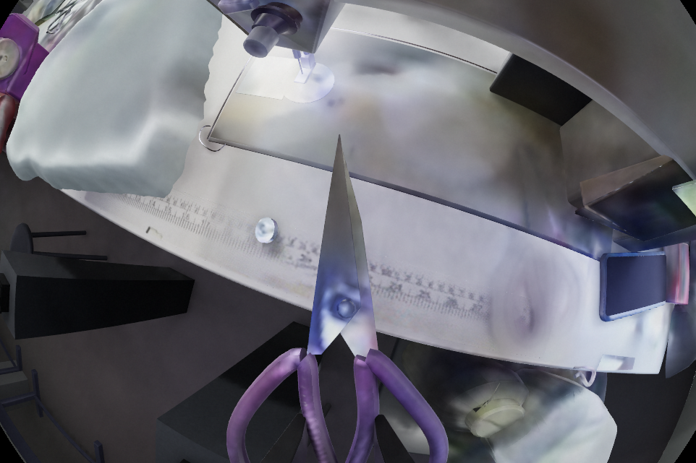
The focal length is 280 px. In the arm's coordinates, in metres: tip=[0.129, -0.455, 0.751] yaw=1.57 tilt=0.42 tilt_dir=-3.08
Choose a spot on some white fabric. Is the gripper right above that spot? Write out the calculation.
White fabric: at (142, 100)
Going straight down, the gripper lands at: (354, 291)
Gap right in the image ≈ -0.201 m
Gap up in the image ≈ 0.225 m
Image right, in the arm's axes = (cos(yaw), sin(yaw)) = (cos(1.57), sin(1.57)) = (0.001, 1.000)
Image up, in the arm's axes = (-sin(yaw), cos(yaw)) = (-1.000, 0.001)
Move = gap right × image right + gap up × image up = -0.201 × (0.001, 1.000) + 0.225 × (-1.000, 0.001) = (-0.225, -0.201) m
Target = tip + move = (0.129, -0.455) + (-0.225, -0.201) = (-0.096, -0.656) m
Distance to move = √((-0.225)² + (-0.201)²) = 0.302 m
Lined up (within 0.02 m)? 0.302 ≥ 0.02, so no
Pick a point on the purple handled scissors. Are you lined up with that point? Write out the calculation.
Purple handled scissors: at (338, 267)
Going straight down, the gripper lands at: (354, 291)
Gap right in the image ≈ 0.002 m
Gap up in the image ≈ 0.070 m
Image right, in the arm's axes = (cos(yaw), sin(yaw)) = (cos(1.57), sin(1.57)) = (0.001, 1.000)
Image up, in the arm's axes = (-sin(yaw), cos(yaw)) = (-1.000, 0.001)
Move = gap right × image right + gap up × image up = 0.002 × (0.001, 1.000) + 0.070 × (-1.000, 0.001) = (-0.070, 0.002) m
Target = tip + move = (0.129, -0.455) + (-0.070, 0.002) = (0.059, -0.453) m
Distance to move = √((-0.070)² + 0.002²) = 0.070 m
Lined up (within 0.02 m)? 0.070 ≥ 0.02, so no
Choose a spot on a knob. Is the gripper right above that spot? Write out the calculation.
Knob: at (263, 40)
Going straight down, the gripper lands at: (354, 291)
Gap right in the image ≈ -0.037 m
Gap up in the image ≈ 0.179 m
Image right, in the arm's axes = (cos(yaw), sin(yaw)) = (cos(1.57), sin(1.57)) = (0.001, 1.000)
Image up, in the arm's axes = (-sin(yaw), cos(yaw)) = (-1.000, 0.001)
Move = gap right × image right + gap up × image up = -0.037 × (0.001, 1.000) + 0.179 × (-1.000, 0.001) = (-0.179, -0.037) m
Target = tip + move = (0.129, -0.455) + (-0.179, -0.037) = (-0.050, -0.492) m
Distance to move = √((-0.179)² + (-0.037)²) = 0.183 m
Lined up (within 0.02 m)? 0.183 ≥ 0.02, so no
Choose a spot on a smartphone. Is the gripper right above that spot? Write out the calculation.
Smartphone: at (618, 279)
Going straight down, the gripper lands at: (354, 291)
Gap right in the image ≈ 0.302 m
Gap up in the image ≈ 0.044 m
Image right, in the arm's axes = (cos(yaw), sin(yaw)) = (cos(1.57), sin(1.57)) = (0.001, 1.000)
Image up, in the arm's axes = (-sin(yaw), cos(yaw)) = (-1.000, 0.001)
Move = gap right × image right + gap up × image up = 0.302 × (0.001, 1.000) + 0.044 × (-1.000, 0.001) = (-0.044, 0.302) m
Target = tip + move = (0.129, -0.455) + (-0.044, 0.302) = (0.085, -0.153) m
Distance to move = √((-0.044)² + 0.302²) = 0.305 m
Lined up (within 0.02 m)? 0.305 ≥ 0.02, so no
